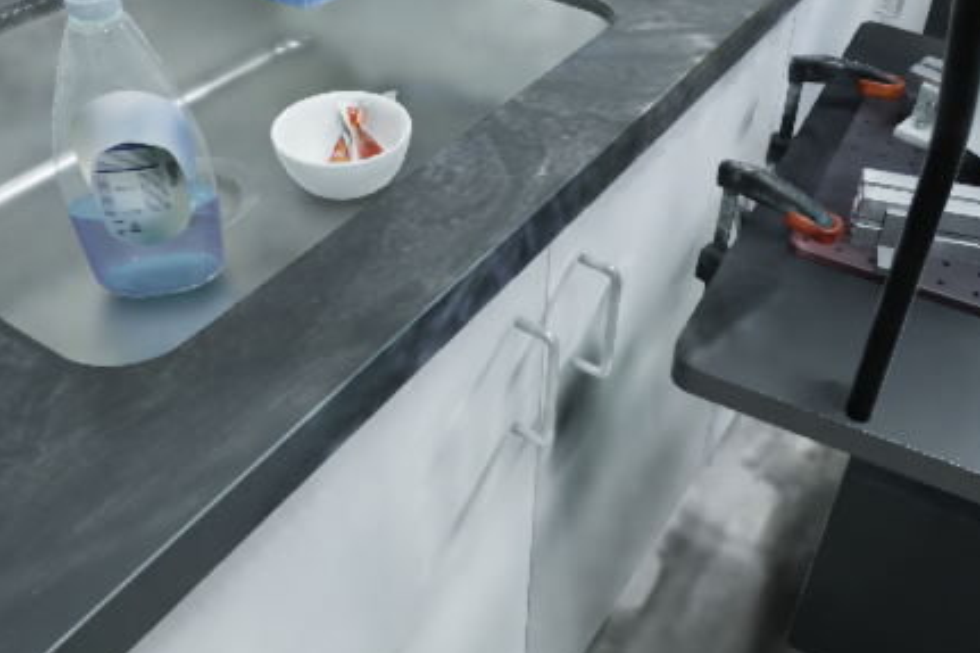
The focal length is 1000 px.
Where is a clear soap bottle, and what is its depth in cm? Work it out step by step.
Pixel: (144, 194)
Edges: (54, 168), (204, 138)
Size in pixels = √((204 - 54)² + (168 - 138)²) = 153 px
True size ≈ 10.1 cm
Distance = focal length · true size / size in pixels = 1000 · 10.1 / 153 = 66.0 cm
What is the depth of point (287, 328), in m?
0.52
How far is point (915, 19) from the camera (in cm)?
164.2
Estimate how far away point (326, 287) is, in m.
0.55
